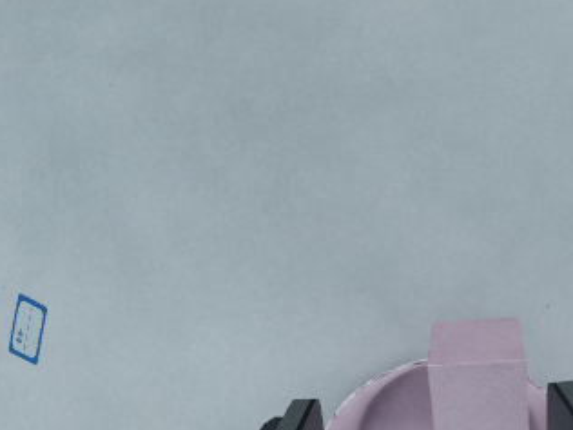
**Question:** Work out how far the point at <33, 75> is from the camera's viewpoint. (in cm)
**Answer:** It's roughly 31.7 cm from the lens.

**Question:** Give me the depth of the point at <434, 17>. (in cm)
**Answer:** The camera is 25.8 cm from the point at <434, 17>.

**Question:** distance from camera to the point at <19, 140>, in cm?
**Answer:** About 31.9 cm.

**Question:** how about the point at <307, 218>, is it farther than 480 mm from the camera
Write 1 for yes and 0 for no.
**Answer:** 0

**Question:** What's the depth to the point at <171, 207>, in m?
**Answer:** The depth is 0.292 m.

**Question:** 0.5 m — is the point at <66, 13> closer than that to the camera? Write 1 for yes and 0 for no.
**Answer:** 1

